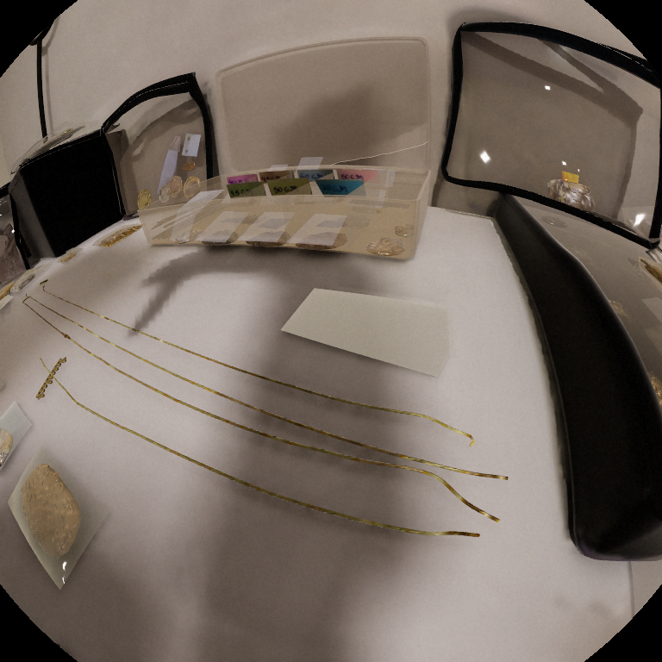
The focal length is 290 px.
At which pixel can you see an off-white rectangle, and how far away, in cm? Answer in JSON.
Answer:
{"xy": [384, 318], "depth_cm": 12.0}

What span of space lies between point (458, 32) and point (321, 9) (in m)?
0.140

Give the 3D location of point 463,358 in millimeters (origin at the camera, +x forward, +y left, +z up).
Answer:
(102, -51, -10)

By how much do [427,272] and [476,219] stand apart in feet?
0.432

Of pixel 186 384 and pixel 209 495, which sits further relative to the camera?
pixel 186 384

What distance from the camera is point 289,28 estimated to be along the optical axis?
18.2 centimetres

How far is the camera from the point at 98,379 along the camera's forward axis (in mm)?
102

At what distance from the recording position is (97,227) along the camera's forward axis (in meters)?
0.343

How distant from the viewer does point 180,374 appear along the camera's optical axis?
0.104 m

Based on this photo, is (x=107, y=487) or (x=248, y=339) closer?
(x=107, y=487)

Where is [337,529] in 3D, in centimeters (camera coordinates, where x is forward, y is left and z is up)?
(6.0, -0.2, -5.0)

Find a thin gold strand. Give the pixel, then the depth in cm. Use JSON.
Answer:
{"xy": [360, 521], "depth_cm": 6.0}

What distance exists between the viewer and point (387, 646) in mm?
35

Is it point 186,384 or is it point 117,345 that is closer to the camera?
point 186,384

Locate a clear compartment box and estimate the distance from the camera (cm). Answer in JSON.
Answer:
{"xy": [344, 85], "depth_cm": 21.6}

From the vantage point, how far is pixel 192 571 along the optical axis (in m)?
0.049

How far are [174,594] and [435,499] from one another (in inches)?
2.92

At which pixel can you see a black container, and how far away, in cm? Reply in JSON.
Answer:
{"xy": [75, 194], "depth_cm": 28.0}

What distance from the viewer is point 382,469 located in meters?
0.072

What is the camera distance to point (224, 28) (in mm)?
189

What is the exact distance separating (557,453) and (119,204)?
1.940 ft
